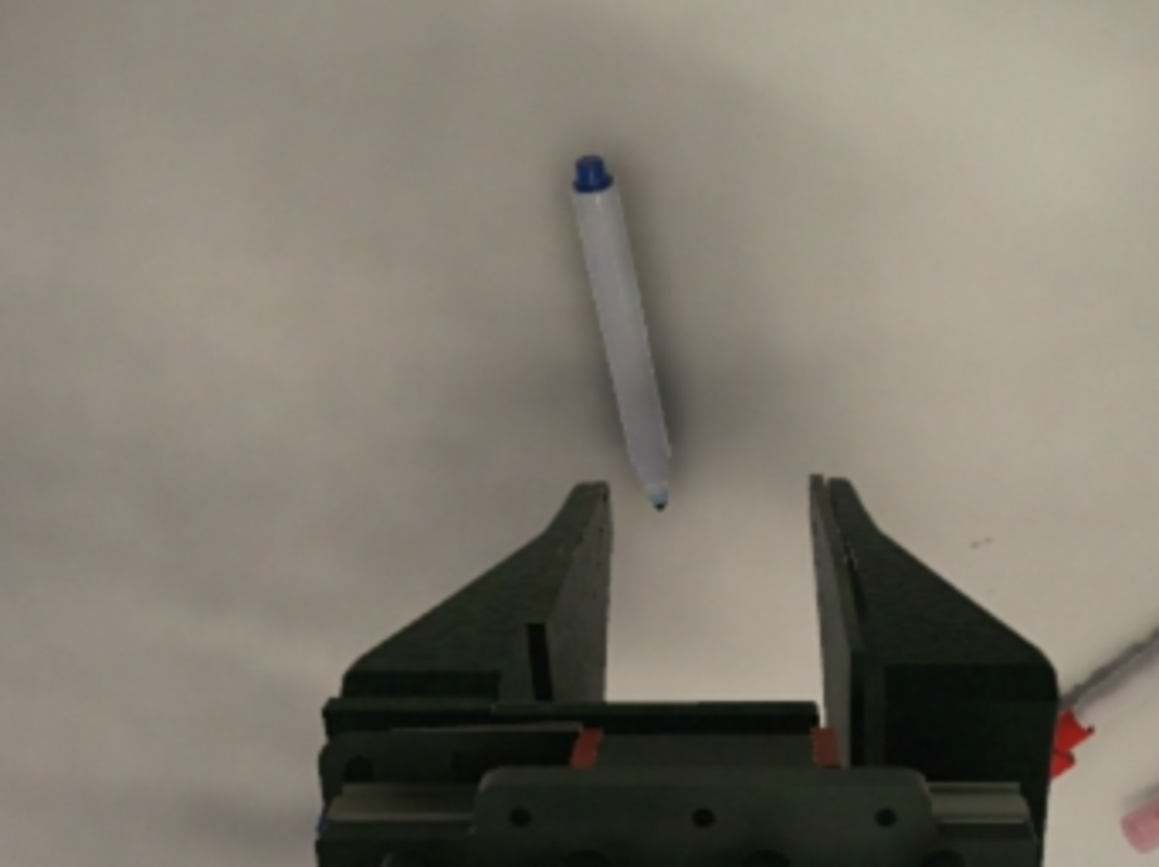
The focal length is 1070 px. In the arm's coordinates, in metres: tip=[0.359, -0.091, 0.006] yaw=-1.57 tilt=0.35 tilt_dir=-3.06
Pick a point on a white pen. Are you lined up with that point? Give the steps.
White pen: pixel (628, 387)
Going straight down, the gripper lands at: (718, 411)
Offset right in the picture ≈ -0.019 m
Offset up in the picture ≈ 0.013 m
Picture right, in the arm's axes = (cos(yaw), sin(yaw)) = (cos(-1.57), sin(-1.57)) = (0.001, -1.000)
Picture up, in the arm's axes = (-sin(yaw), cos(yaw)) = (1.000, 0.001)
Move = offset right × picture right + offset up × picture up = -0.019 × (0.001, -1.000) + 0.013 × (1.000, 0.001) = (0.013, 0.019) m
Target = tip + move = (0.359, -0.091) + (0.013, 0.019) = (0.372, -0.072) m
Length of the move = √(0.013² + 0.019²) = 0.023 m
Lined up (within 0.02 m)? 0.023 ≥ 0.02, so no
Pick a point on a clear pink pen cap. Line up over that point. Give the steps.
Clear pink pen cap: pixel (1140, 824)
Going straight down, the gripper lands at: (718, 411)
Offset right in the picture ≈ 0.133 m
Offset up in the picture ≈ -0.159 m
Picture right, in the arm's axes = (cos(yaw), sin(yaw)) = (cos(-1.57), sin(-1.57)) = (0.001, -1.000)
Picture up, in the arm's axes = (-sin(yaw), cos(yaw)) = (1.000, 0.001)
Move = offset right × picture right + offset up × picture up = 0.133 × (0.001, -1.000) + (-0.159) × (1.000, 0.001) = (-0.159, -0.133) m
Target = tip + move = (0.359, -0.091) + (-0.159, -0.133) = (0.200, -0.224) m
Length of the move = √((-0.159)² + (-0.133)²) = 0.207 m
Already lined up (within 0.02 m)? 0.207 ≥ 0.02, so no
